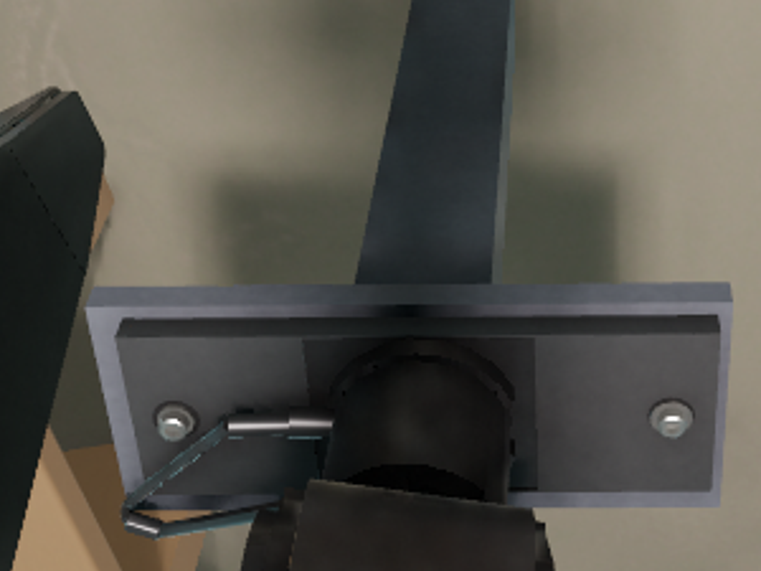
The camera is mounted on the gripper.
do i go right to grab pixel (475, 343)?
No
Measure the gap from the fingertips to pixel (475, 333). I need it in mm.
It measures 369mm.
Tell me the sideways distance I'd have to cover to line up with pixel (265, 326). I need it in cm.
Around 10.0cm left.
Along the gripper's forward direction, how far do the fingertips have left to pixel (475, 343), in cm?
13.3cm in the pointing direction.
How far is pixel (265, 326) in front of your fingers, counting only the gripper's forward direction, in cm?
Pixel (265, 326) is 13.9cm ahead.
